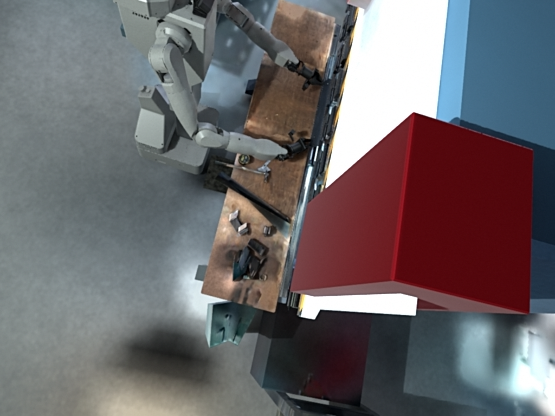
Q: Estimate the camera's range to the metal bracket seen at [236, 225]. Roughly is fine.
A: 2.0 metres
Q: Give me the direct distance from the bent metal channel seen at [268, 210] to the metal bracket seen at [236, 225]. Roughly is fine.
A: 0.2 metres
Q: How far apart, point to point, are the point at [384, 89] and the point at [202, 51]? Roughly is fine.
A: 0.9 metres
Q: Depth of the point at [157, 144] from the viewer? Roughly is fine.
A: 2.7 metres
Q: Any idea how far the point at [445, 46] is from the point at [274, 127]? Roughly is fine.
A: 1.3 metres
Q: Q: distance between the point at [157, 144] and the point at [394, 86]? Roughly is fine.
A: 1.9 metres
